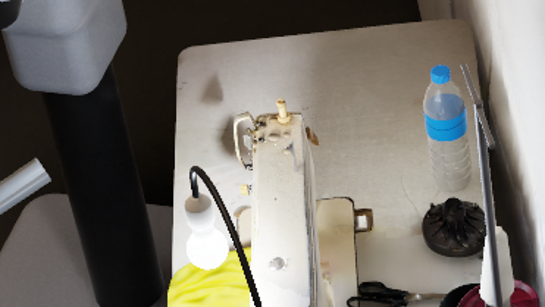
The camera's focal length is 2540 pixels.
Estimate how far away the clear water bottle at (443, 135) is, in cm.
397.3
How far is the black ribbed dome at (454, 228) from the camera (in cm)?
391.4
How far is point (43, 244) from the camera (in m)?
4.788
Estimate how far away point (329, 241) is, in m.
3.964
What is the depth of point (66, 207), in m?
4.854
